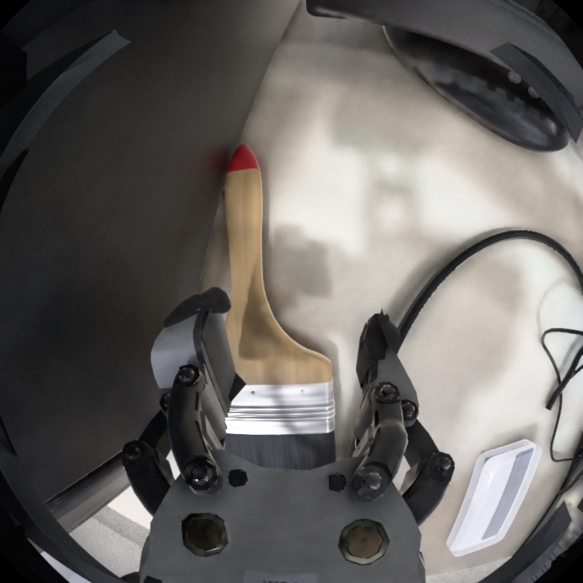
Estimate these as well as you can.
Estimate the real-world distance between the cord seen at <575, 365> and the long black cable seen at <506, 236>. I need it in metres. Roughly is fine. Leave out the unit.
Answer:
0.14
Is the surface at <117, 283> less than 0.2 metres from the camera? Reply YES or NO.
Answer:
YES.
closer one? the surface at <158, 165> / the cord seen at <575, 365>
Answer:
surface at <158, 165>
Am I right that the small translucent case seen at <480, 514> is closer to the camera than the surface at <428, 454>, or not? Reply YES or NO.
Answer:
NO.
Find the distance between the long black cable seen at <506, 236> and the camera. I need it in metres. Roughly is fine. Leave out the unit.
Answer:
0.15
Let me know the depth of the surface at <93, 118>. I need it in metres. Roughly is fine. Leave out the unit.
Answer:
0.06
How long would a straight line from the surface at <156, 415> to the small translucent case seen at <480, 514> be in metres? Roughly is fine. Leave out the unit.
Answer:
0.26
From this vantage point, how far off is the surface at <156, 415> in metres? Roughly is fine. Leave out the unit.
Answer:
0.08
